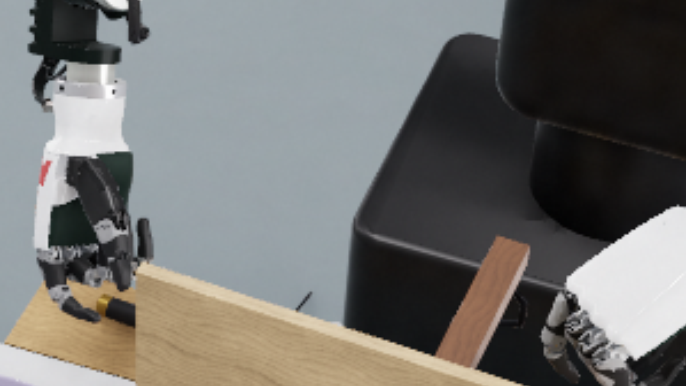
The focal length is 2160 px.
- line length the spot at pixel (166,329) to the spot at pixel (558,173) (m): 0.58
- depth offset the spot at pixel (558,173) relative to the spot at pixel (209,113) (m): -1.33
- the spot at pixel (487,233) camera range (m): 1.83
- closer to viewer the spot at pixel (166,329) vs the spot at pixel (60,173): spot at pixel (166,329)
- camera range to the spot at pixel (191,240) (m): 2.94
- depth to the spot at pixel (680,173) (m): 1.79
